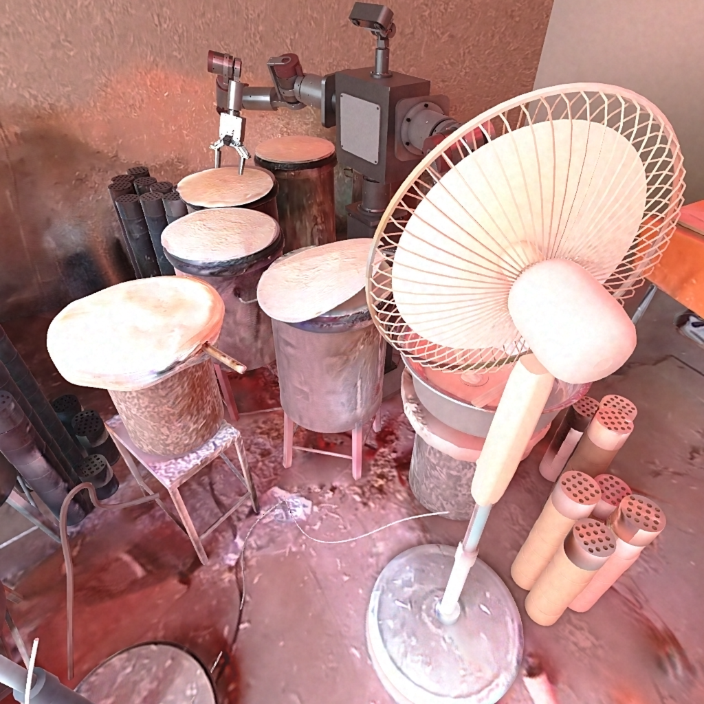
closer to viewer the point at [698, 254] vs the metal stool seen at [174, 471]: the metal stool seen at [174, 471]
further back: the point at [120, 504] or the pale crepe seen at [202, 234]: the pale crepe seen at [202, 234]
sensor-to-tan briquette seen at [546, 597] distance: 4 feet
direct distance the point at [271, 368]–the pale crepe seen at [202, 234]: 3 feet
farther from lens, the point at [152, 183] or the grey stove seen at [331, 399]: the point at [152, 183]
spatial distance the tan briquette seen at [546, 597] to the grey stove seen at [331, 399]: 3 feet
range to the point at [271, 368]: 7 feet
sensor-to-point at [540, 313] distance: 2 feet
